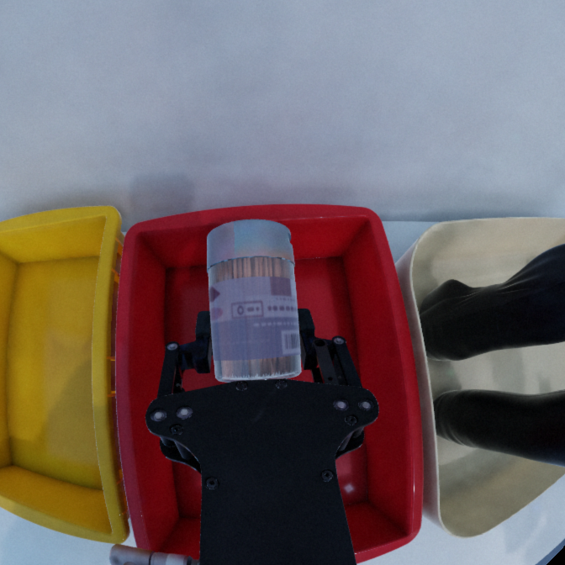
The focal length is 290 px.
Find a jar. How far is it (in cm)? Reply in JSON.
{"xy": [252, 335], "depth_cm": 13.0}
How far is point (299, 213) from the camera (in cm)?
19.0
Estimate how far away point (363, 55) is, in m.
0.113
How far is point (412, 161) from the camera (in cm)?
19.1
